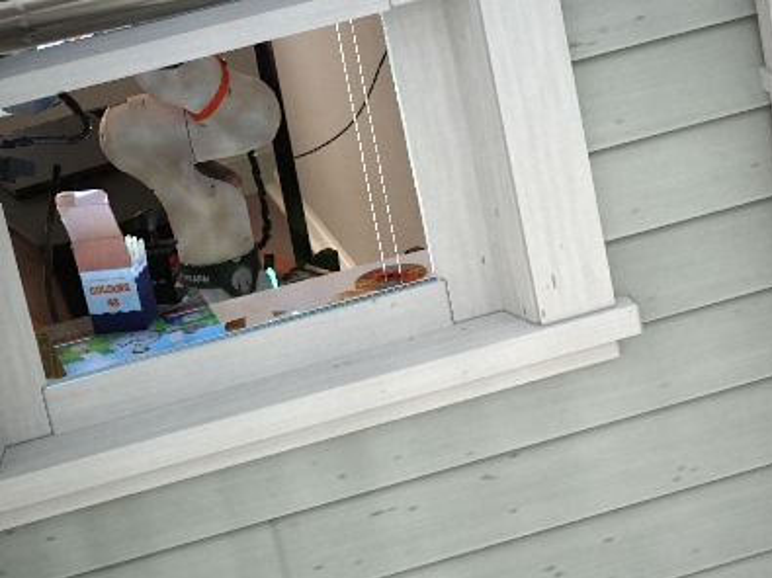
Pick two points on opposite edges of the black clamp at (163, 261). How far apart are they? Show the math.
True size ≈ 12.6 cm
Endpoints: (148, 208), (176, 304)
Apparent size = √((176 - 148)² + (304 - 208)²) = 100 px
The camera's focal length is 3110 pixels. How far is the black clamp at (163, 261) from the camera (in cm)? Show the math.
Distance from the camera = focal length · true size / apparent size = 3110 · 12.6 / 100 = 391.9 cm
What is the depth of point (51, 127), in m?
5.04
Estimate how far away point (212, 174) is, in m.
4.72
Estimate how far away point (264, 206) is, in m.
4.55
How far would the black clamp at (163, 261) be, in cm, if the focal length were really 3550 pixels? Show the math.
Distance from the camera = focal length · true size / apparent size = 3550 · 12.6 / 100 = 447.3 cm
